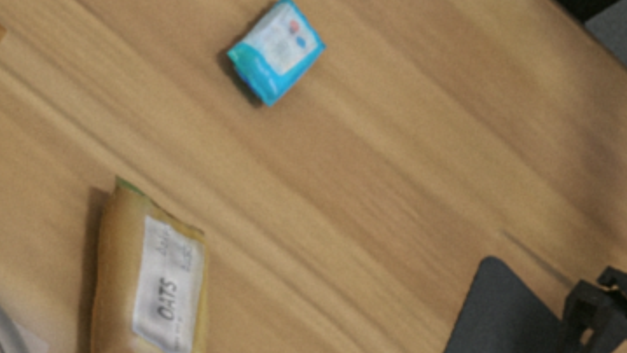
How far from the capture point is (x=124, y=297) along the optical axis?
1108 millimetres

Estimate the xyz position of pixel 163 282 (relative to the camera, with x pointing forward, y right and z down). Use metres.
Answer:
(1.131, -0.083, 0.059)

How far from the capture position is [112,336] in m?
1.096

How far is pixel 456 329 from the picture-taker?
1.339 meters

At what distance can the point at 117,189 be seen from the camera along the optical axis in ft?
3.777

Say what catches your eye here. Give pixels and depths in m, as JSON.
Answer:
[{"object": "light blue packet", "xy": [262, 65], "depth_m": 1.292}, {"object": "golden-brown packet", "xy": [138, 334], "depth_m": 1.100}]

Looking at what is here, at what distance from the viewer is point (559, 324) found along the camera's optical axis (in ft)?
4.660

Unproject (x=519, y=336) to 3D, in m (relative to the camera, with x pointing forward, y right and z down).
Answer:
(1.383, 0.140, 0.108)

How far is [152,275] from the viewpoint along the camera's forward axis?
1126mm

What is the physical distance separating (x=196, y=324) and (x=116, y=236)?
66 mm

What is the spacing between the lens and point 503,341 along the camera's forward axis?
4.488 ft

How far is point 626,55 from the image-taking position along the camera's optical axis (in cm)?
316.3

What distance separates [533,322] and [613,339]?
0.096 meters

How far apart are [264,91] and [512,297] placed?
0.785 ft
